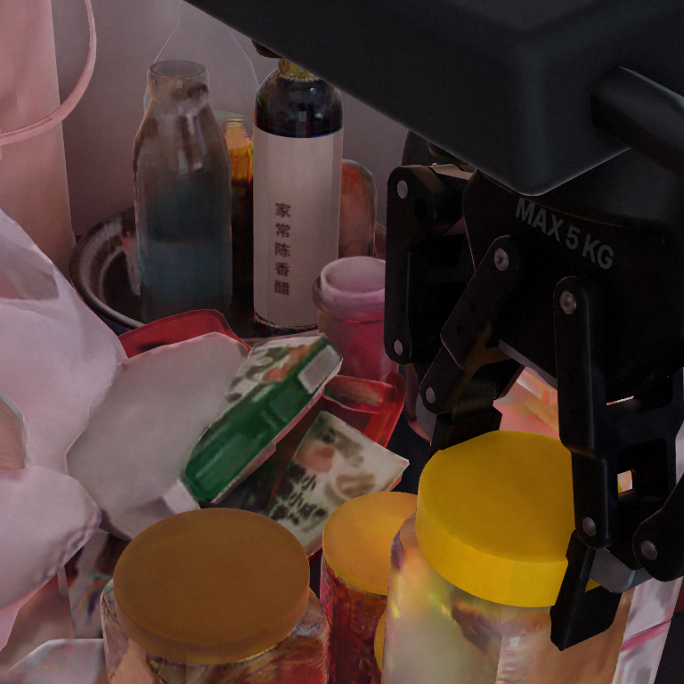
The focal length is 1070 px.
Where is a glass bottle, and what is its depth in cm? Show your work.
Position in the image: (187, 210)
Edges: (133, 192), (230, 190)
Size in the image = sqrt((230 - 133)**2 + (192 - 190)**2) = 97 px
True size ~ 6.8 cm
Distance = focal length * true size / size in the image = 1070 * 6.8 / 97 = 75.0 cm
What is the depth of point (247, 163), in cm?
82.6
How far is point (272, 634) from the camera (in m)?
0.413
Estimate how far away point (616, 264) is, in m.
0.246
